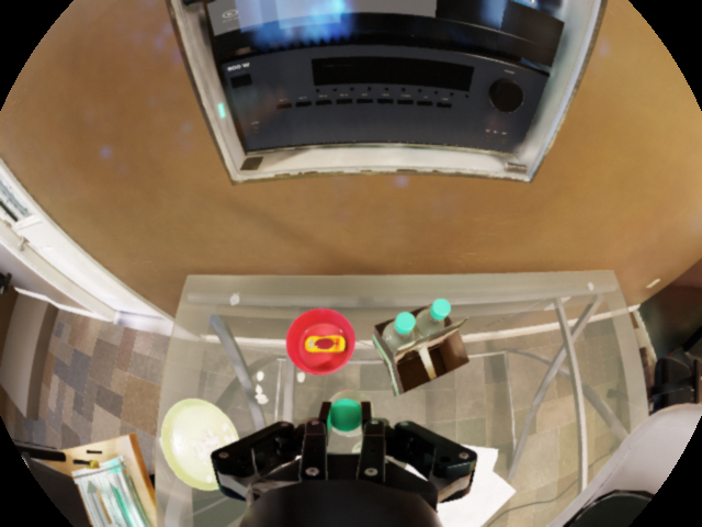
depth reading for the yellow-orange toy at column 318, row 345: 0.457 m
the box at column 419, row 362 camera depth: 0.452 m
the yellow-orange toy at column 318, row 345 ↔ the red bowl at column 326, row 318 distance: 0.054 m
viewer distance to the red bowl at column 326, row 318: 0.487 m
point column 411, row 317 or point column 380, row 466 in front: Point column 380, row 466
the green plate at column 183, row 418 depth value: 0.387 m
